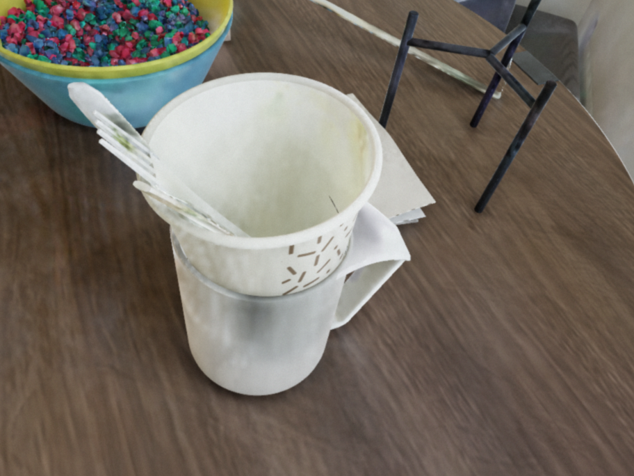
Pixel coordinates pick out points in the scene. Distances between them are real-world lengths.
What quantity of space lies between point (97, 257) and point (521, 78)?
0.41m

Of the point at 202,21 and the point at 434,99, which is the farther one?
the point at 434,99

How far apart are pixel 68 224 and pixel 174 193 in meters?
0.18

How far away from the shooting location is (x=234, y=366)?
24.6 cm

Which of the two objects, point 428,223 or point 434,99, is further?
point 434,99

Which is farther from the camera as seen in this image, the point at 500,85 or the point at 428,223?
the point at 500,85

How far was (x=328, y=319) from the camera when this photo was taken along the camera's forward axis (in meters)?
0.24

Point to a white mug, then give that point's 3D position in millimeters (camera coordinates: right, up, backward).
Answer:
[239,330], at (-33, -39, -217)

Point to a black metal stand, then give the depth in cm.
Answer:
(395, 80), 36.6 cm

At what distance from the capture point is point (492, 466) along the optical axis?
27.1cm

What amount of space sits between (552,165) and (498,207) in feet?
0.25

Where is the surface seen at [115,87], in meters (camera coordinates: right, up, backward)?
(-0.127, 0.094, -0.329)

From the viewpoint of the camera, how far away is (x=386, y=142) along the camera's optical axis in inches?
15.01

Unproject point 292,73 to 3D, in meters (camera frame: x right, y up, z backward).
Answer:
(-0.022, 0.145, -0.464)

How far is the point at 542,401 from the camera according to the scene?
0.30 metres

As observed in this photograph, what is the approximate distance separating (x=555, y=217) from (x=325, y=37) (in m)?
0.27

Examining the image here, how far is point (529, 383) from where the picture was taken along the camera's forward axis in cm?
30.4

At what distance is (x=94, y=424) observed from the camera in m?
0.26

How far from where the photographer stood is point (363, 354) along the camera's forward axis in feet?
0.99
